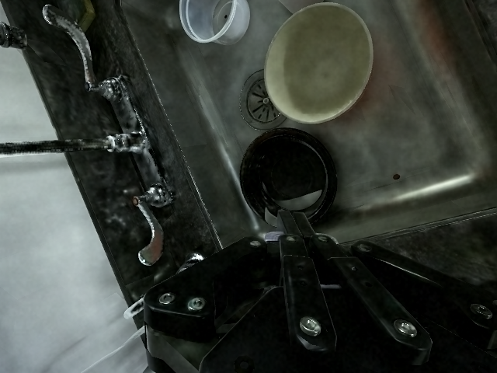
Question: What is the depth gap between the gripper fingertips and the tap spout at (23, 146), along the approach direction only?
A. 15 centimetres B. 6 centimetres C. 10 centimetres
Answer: A

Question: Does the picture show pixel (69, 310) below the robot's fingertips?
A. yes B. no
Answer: A

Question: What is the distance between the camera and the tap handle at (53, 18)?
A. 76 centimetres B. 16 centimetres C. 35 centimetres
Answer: C

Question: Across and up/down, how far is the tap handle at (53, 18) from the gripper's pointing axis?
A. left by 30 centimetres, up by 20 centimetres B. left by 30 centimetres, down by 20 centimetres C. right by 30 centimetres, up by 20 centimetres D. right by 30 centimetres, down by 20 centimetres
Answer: A

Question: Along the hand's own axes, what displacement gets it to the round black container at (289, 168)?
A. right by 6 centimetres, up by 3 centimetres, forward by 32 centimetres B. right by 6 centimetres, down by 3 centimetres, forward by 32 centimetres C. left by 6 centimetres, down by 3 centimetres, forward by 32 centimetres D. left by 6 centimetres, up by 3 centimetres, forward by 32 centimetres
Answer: B

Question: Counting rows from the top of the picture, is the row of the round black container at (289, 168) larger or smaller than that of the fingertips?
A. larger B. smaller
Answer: B

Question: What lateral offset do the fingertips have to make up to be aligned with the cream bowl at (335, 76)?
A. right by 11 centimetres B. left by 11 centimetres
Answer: A

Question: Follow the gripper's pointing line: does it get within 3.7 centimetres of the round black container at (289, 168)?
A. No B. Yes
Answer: A

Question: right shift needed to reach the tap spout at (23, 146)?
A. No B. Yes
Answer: A

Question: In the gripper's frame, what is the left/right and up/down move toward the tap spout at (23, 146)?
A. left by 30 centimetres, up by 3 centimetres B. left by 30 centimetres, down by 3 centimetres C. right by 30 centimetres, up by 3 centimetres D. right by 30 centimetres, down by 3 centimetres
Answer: A

